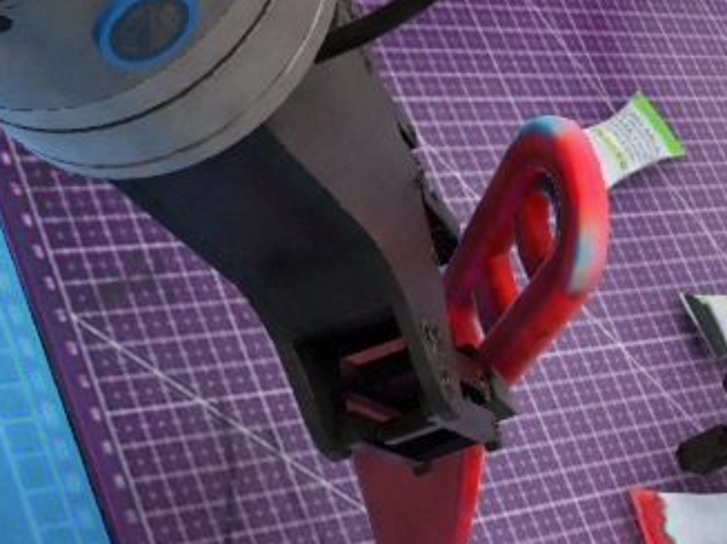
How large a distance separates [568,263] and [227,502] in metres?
0.183

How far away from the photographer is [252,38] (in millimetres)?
245

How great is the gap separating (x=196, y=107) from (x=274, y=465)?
28.1 centimetres

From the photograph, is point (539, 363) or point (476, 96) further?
point (476, 96)

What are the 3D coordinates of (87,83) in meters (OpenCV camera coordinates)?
(-0.034, -0.024, 0.237)

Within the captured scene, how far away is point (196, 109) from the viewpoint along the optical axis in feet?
0.816

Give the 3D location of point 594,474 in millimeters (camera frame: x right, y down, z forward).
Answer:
(74, 65, 584)

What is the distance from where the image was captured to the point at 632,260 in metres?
0.648

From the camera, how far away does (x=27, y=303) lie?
505 millimetres

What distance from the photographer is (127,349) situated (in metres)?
0.513

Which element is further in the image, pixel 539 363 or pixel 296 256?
pixel 539 363

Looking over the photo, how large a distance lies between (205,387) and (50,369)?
4.5 cm

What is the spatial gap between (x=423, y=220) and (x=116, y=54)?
13.0 cm

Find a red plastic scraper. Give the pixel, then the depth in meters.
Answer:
[485, 245], 0.388 meters

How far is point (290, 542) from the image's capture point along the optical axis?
0.508m

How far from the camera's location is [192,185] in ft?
0.920

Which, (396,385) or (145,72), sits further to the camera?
(396,385)

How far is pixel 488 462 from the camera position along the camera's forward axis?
0.562 meters
